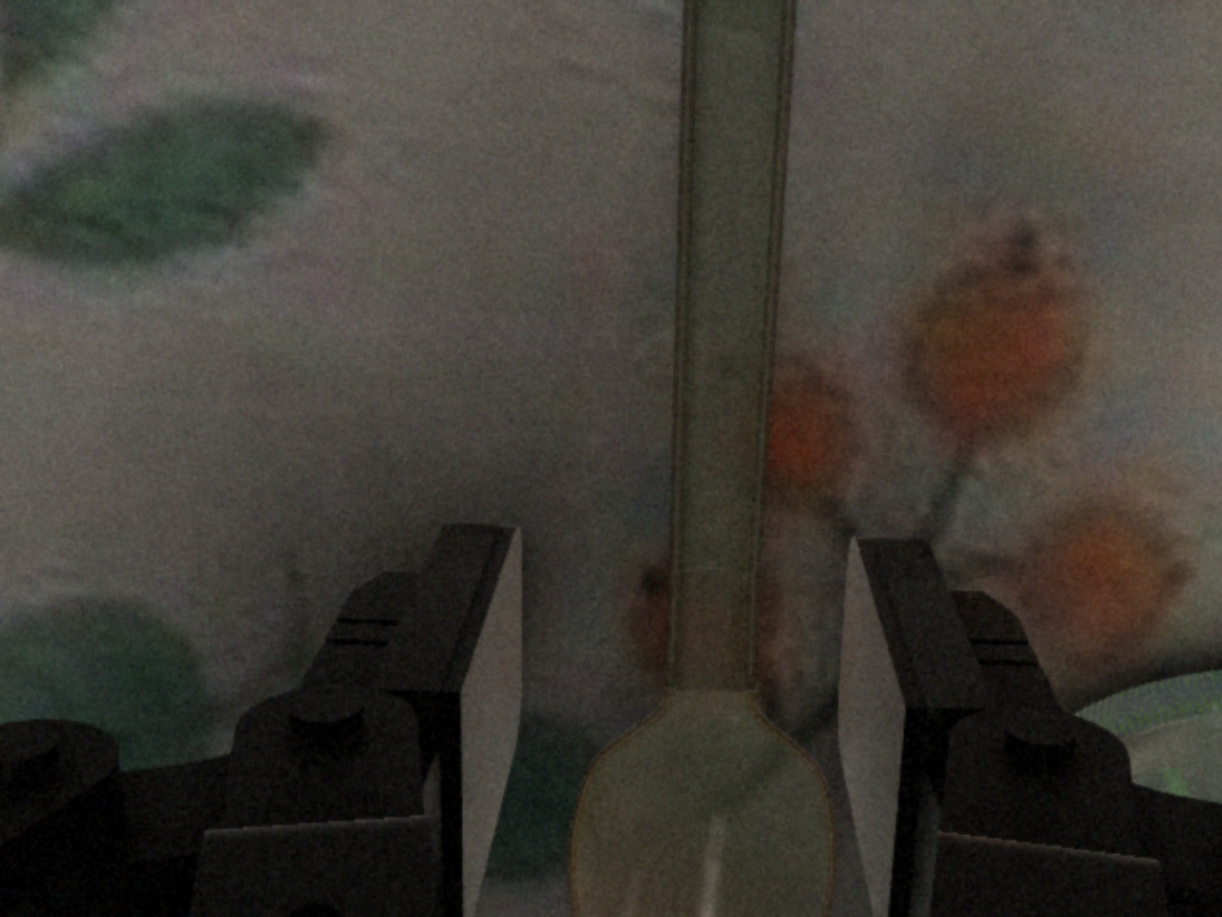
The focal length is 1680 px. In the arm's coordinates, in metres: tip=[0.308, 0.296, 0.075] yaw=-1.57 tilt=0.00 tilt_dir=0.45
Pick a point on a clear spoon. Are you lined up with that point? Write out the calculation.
Clear spoon: pixel (643, 814)
Where the gripper would land: (684, 571)
Gap right in the image ≈ -0.004 m
Gap up in the image ≈ -0.030 m
Image right, in the arm's axes = (cos(yaw), sin(yaw)) = (cos(-1.57), sin(-1.57)) = (0.001, -1.000)
Image up, in the arm's axes = (-sin(yaw), cos(yaw)) = (1.000, 0.001)
Move = gap right * image right + gap up * image up = -0.004 * (0.001, -1.000) + (-0.030) * (1.000, 0.001) = (-0.030, 0.004) m
Goal = tip + move = (0.308, 0.296) + (-0.030, 0.004) = (0.278, 0.300) m
Distance to move = sqrt((-0.030)^2 + 0.004^2) = 0.030 m
Lined up (within 0.02 m)? 0.030 >= 0.02, so no
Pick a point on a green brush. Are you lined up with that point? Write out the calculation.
Green brush: pixel (1207, 708)
Where the gripper would land: (684, 571)
Gap right in the image ≈ 0.054 m
Gap up in the image ≈ -0.012 m
Image right, in the arm's axes = (cos(yaw), sin(yaw)) = (cos(-1.57), sin(-1.57)) = (0.001, -1.000)
Image up, in the arm's axes = (-sin(yaw), cos(yaw)) = (1.000, 0.001)
Move = gap right * image right + gap up * image up = 0.054 * (0.001, -1.000) + (-0.012) * (1.000, 0.001) = (-0.012, -0.054) m
Goal = tip + move = (0.308, 0.296) + (-0.012, -0.054) = (0.296, 0.242) m
Distance to move = sqrt((-0.012)^2 + (-0.054)^2) = 0.055 m
Lined up (within 0.02 m)? 0.055 >= 0.02, so no
